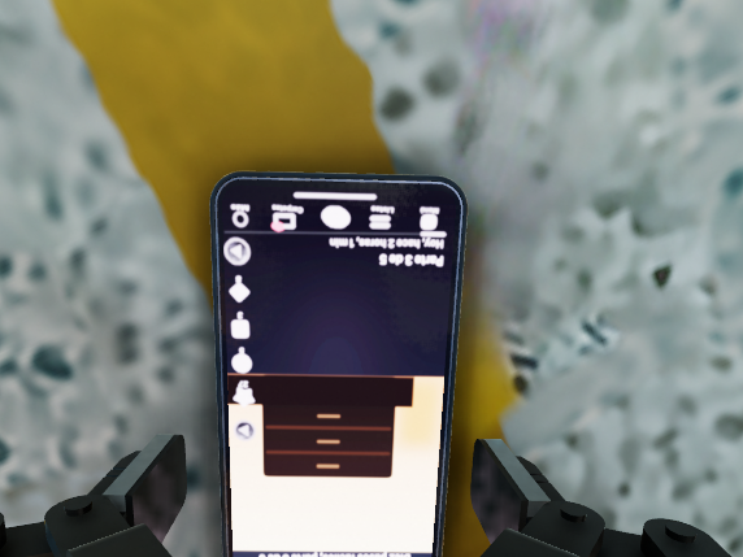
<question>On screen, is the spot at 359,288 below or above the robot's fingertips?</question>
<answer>above</answer>
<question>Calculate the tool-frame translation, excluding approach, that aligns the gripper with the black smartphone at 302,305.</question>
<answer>0.8 centimeters to the left and 4.6 centimeters up</answer>
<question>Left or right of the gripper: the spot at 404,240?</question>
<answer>right</answer>
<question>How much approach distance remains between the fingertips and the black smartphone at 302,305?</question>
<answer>approx. 0.8 centimeters</answer>
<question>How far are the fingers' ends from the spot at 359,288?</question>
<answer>approx. 5.3 centimeters</answer>
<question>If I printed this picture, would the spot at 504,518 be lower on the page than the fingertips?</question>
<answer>yes</answer>
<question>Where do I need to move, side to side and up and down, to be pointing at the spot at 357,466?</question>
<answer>0.9 centimeters to the right and 0.7 centimeters down</answer>
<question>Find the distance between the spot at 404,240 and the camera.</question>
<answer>approx. 14.6 centimeters</answer>
